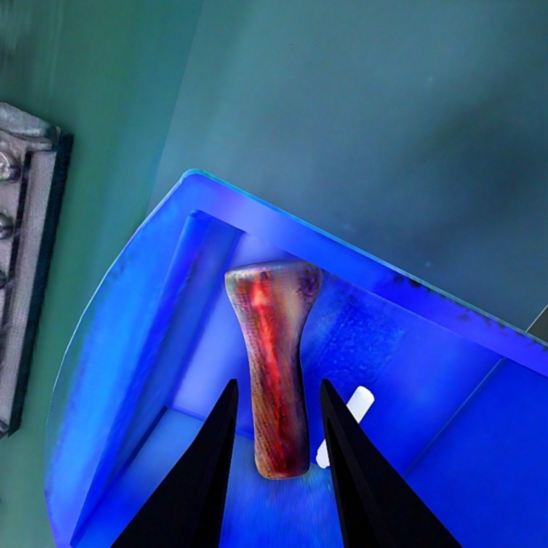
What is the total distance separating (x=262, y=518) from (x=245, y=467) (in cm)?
2.3

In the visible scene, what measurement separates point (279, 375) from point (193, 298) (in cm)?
6.0

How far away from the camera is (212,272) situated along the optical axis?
93mm

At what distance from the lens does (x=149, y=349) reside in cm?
6.2

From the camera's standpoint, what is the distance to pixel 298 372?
0.345ft

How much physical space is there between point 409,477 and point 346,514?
0.383ft

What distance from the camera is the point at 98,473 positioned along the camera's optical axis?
0.227 feet

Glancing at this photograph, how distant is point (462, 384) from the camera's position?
128mm

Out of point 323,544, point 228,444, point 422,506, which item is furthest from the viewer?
point 323,544

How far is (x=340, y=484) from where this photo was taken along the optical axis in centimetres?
7.7

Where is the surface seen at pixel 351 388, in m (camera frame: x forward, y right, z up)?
(0.129, 0.051, -0.076)

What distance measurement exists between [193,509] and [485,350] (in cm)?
17.0

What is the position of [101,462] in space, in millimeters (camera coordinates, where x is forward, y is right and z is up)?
(67, -59, -64)

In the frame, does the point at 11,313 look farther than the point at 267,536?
Yes

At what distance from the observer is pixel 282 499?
116 mm

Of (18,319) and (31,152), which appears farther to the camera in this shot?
(18,319)

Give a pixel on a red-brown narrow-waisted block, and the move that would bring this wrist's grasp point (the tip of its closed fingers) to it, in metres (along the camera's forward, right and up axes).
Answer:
[270,326], offset (-0.002, -0.005, 0.031)

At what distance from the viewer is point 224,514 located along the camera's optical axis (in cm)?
10.0
